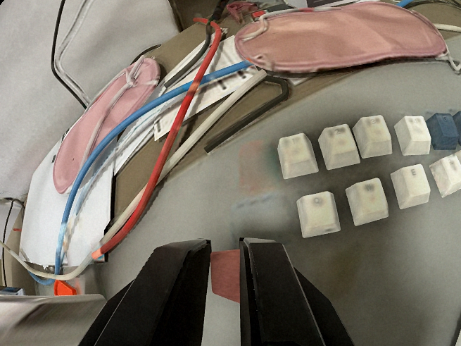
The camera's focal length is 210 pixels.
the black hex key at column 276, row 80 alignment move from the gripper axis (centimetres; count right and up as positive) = [3, 8]
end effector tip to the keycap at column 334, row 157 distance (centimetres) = 6
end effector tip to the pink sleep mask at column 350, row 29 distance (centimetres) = 16
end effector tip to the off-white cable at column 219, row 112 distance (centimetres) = 9
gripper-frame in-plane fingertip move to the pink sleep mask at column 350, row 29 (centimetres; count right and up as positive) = [8, 12]
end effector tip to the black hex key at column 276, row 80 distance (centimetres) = 10
